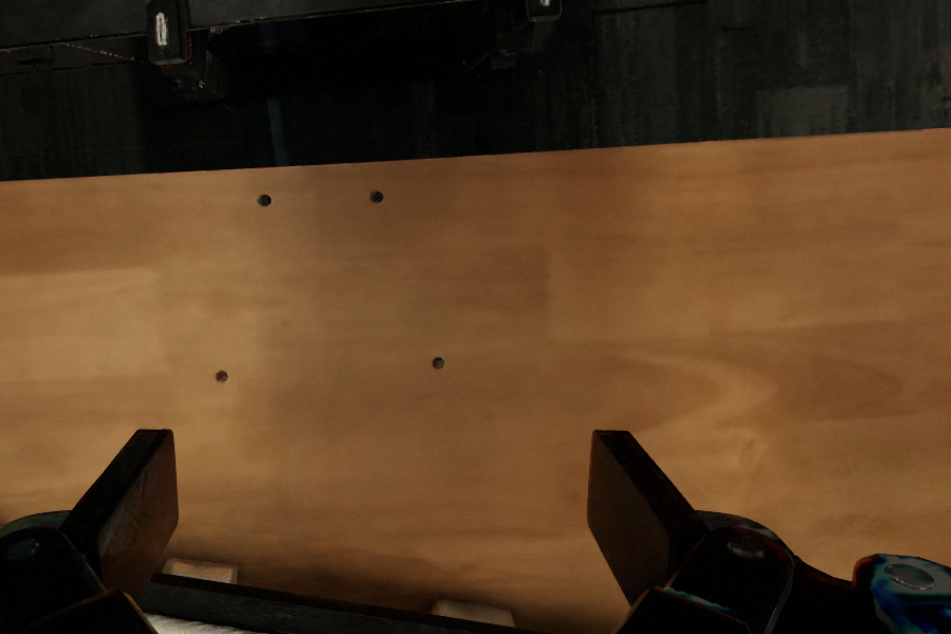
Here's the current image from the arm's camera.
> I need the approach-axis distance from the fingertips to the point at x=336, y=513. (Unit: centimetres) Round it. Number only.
34
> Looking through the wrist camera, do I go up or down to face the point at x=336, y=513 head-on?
down
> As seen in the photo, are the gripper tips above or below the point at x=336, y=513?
above
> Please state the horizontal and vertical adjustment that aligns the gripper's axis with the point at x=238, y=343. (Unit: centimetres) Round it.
left: 10 and down: 9
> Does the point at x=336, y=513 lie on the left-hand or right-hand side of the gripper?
left
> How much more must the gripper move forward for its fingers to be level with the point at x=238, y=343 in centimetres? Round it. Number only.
35
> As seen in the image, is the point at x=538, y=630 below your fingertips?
yes
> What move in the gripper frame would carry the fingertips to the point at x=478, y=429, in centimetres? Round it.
right: 8, down: 16 and forward: 35
